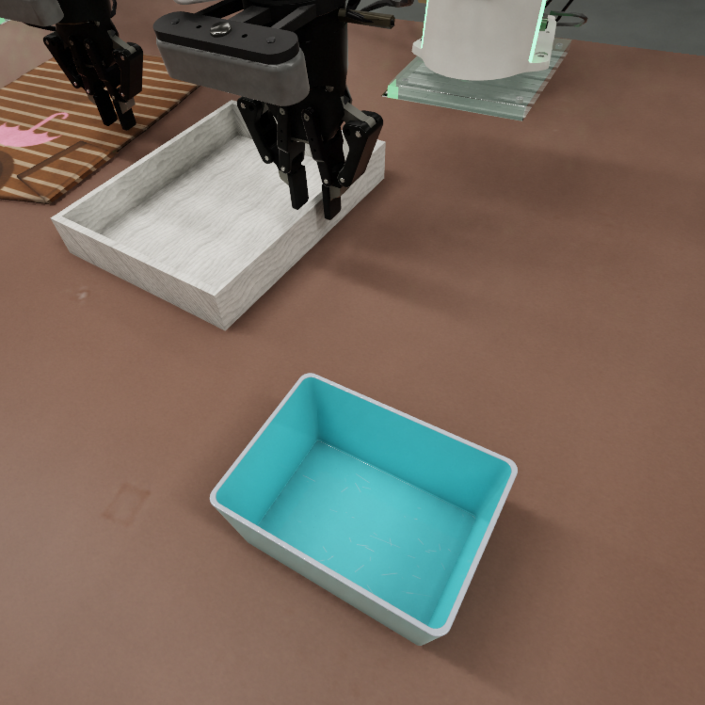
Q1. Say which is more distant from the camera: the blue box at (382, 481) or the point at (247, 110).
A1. the point at (247, 110)

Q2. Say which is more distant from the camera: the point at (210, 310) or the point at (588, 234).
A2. the point at (588, 234)

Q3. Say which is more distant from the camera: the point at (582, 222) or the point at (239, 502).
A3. the point at (582, 222)

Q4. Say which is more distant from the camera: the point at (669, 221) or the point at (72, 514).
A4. the point at (669, 221)

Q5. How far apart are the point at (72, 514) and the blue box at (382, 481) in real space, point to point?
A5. 0.225 metres

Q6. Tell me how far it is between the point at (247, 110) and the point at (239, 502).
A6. 0.350 metres

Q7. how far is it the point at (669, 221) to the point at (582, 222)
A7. 0.085 metres

